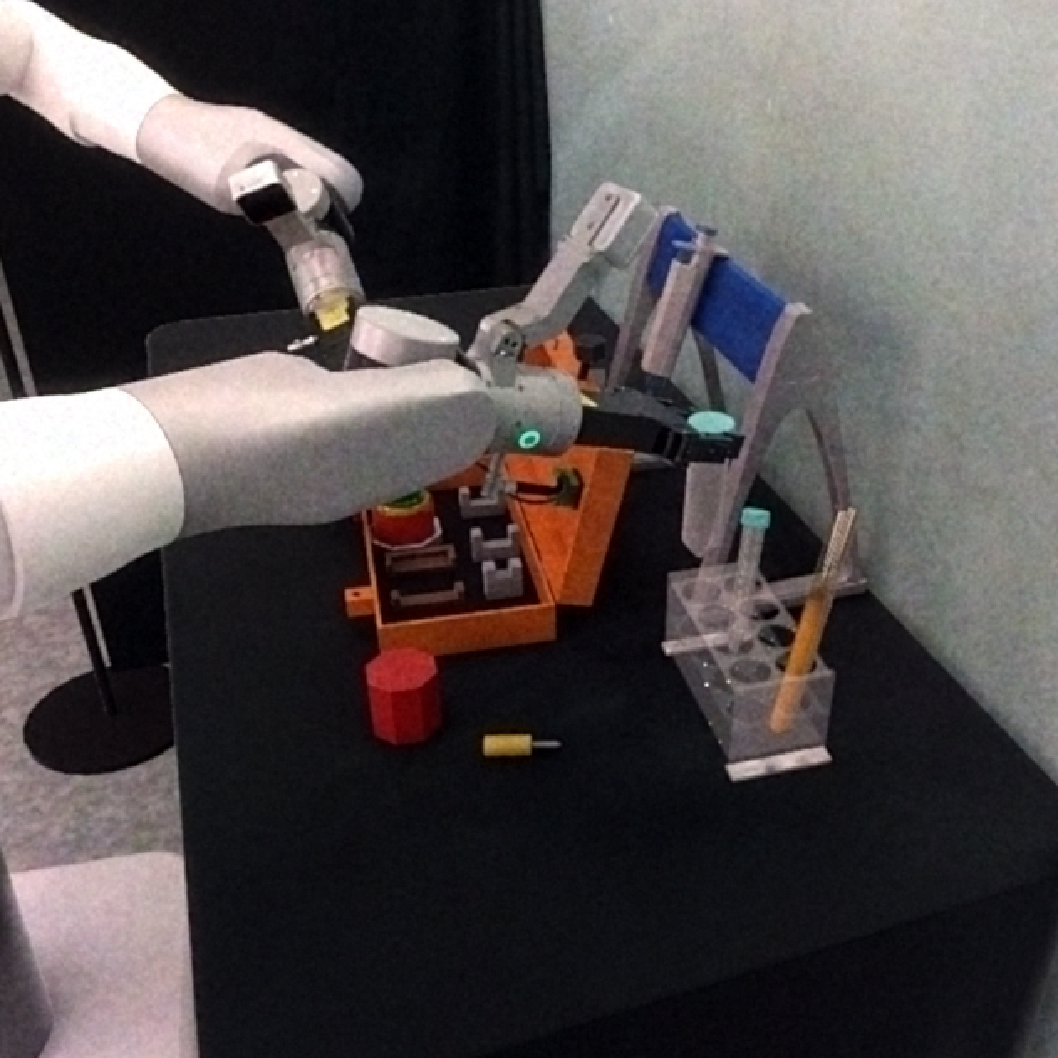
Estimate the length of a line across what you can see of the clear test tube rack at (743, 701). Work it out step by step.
Physical span ≈ 18.1 cm
Edges: (701, 568), (804, 767)
Apparent span = √((804 − 701)² + (767 − 568)²) = 224 px
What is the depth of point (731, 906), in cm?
75.4
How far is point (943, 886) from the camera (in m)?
0.773
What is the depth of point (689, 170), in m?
1.292
